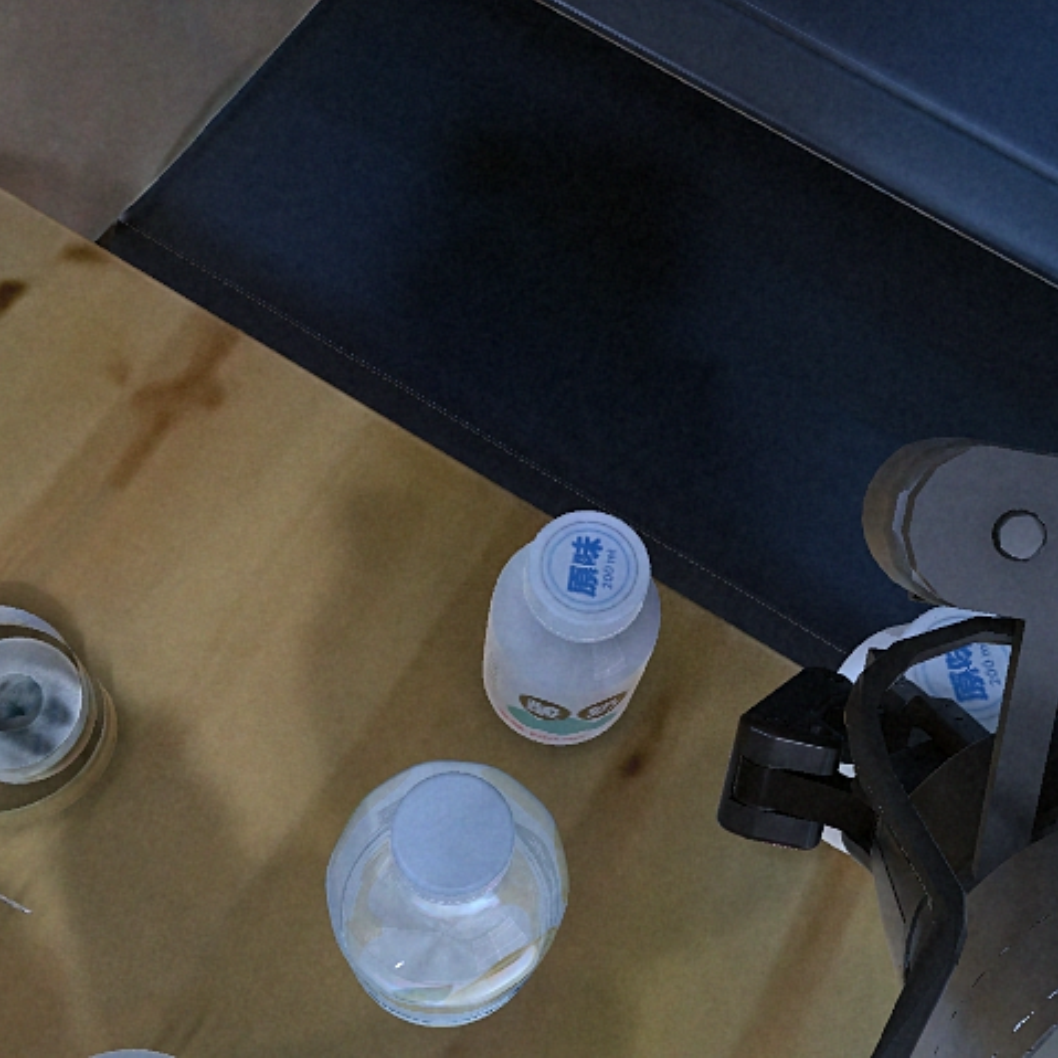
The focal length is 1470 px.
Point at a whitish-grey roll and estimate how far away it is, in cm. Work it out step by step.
Position in the image: (38, 690)
Edge pixels: (22, 638), (22, 783)
Span in pixels = 783 - 638 = 145 px
Physical span ~ 5.2 cm
Depth = focal length * physical span / span in pixels = 1470 * 5.2 / 145 = 52.7 cm
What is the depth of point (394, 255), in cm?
87.7
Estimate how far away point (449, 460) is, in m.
0.606
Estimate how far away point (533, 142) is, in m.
0.921
